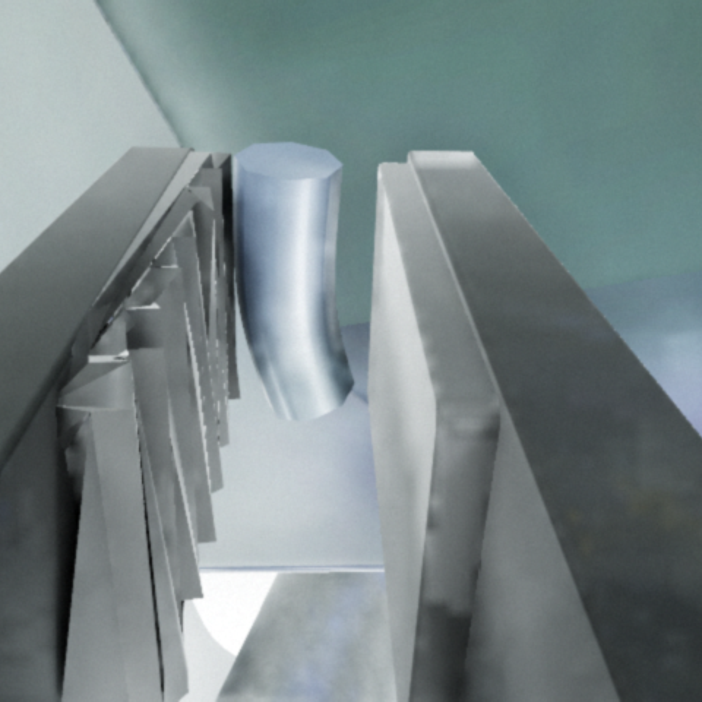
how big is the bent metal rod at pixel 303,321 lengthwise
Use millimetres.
28 mm
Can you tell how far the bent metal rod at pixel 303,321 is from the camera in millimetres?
75 mm
